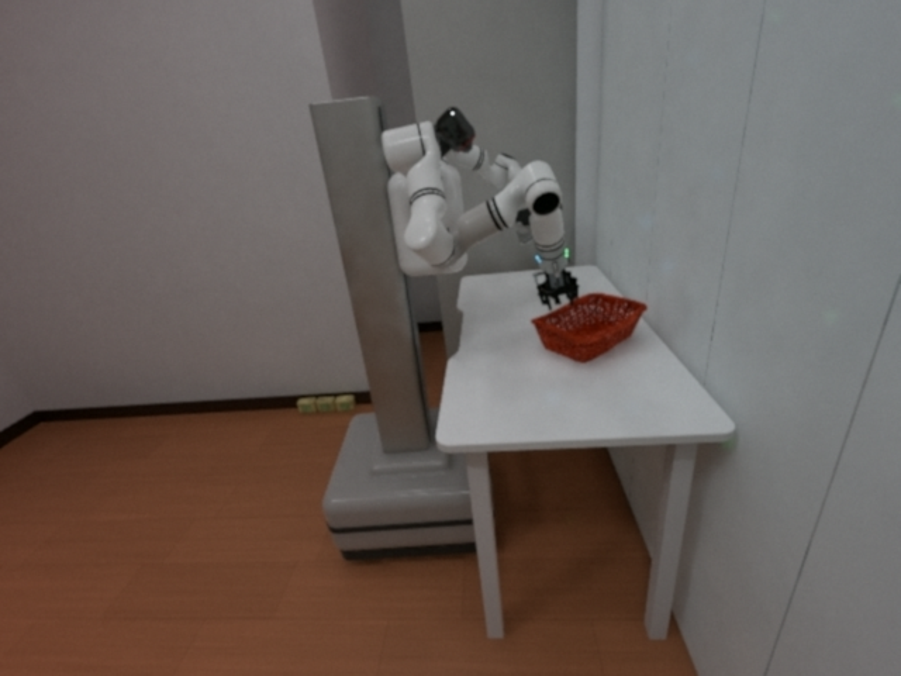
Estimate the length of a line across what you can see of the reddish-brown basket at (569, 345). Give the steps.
Actual size ≈ 29.3 cm
Opposite edges: (544, 347), (642, 302)
Size in pixels = sqrt((642 - 544)^2 + (347 - 302)^2) = 108 px
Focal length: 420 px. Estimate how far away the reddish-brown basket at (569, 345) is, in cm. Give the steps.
Distance = focal length * actual size / size in pixels = 420 * 29.3 / 108 = 113.9 cm
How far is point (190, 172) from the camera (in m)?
1.943
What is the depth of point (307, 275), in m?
2.114
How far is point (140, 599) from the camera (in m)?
1.447
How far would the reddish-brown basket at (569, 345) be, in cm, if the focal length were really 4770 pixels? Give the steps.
Distance = focal length * actual size / size in pixels = 4770 * 29.3 / 108 = 1294.1 cm
